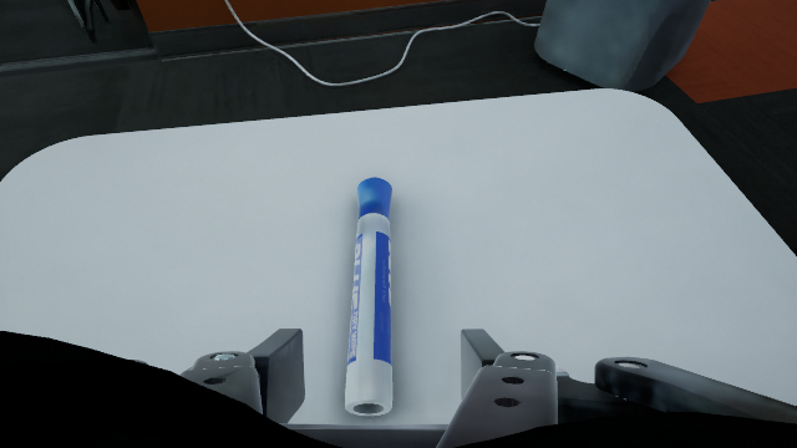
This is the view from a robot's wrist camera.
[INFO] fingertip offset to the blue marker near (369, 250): Left 9 millimetres, up 32 millimetres, forward 70 millimetres
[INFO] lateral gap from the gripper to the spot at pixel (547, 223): Right 84 millimetres
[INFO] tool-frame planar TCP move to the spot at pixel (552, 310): Right 76 millimetres, up 4 millimetres
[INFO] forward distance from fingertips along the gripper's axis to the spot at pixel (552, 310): 71 millimetres
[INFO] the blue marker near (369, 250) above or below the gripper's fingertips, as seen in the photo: Above
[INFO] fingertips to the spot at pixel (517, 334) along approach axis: 64 millimetres
